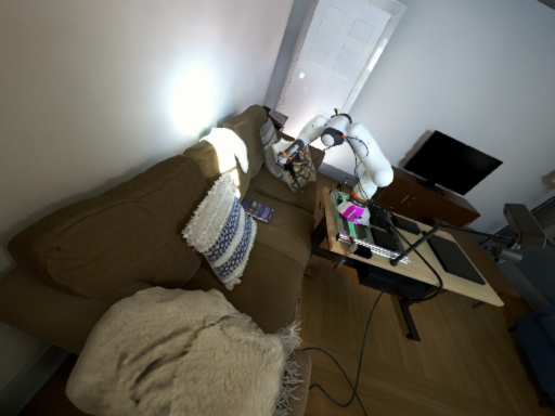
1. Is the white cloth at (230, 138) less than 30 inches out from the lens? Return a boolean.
false
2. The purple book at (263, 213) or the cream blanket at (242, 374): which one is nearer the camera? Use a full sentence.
Of the two, the purple book at (263, 213) and the cream blanket at (242, 374), the one nearest the camera is the cream blanket.
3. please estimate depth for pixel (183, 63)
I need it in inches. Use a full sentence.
From the viewpoint of this photo, pixel (183, 63) is 37.9 inches away.
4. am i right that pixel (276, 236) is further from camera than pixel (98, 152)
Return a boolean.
true
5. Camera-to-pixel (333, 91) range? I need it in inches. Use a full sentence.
The estimated depth of pixel (333, 91) from the camera is 110.2 inches.
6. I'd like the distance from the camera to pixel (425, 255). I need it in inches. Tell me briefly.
The range from the camera to pixel (425, 255) is 53.3 inches.
